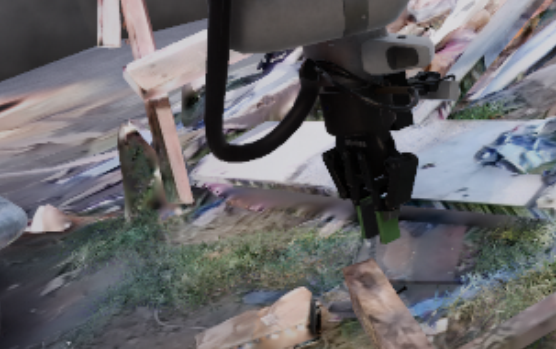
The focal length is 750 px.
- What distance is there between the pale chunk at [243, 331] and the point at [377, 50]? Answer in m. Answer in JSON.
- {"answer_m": 0.340}
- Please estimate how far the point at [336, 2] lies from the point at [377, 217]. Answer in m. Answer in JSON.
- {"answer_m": 0.261}
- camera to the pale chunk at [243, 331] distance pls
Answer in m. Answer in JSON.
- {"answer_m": 0.832}
